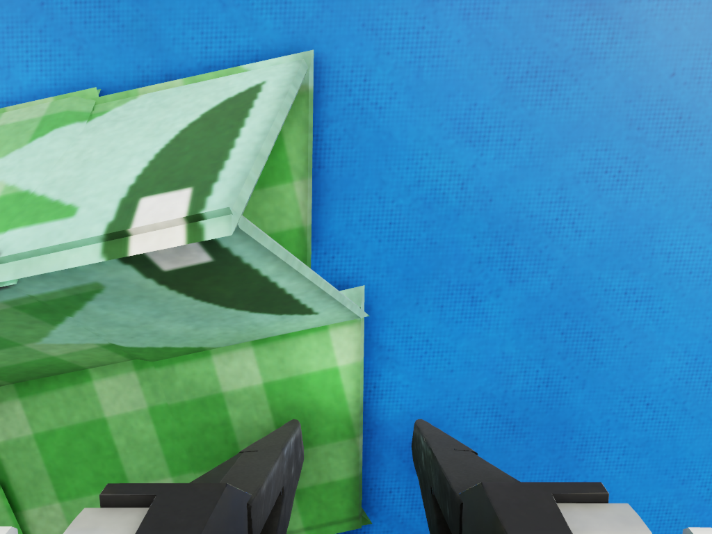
| the spot at (44,424) relative to gripper (cm; positive means left and down and forward) | +10.5, +0.0, +1.1 |
| gripper-frame up/down to the spot at (293,206) (cm; positive means down) | -7.4 |
| the spot at (293,206) ahead of fingertips along the approach axis (cm) | 1.1 |
| lateral gap from the jaws to the spot at (293,206) (cm; count left as positive) | +2.0 |
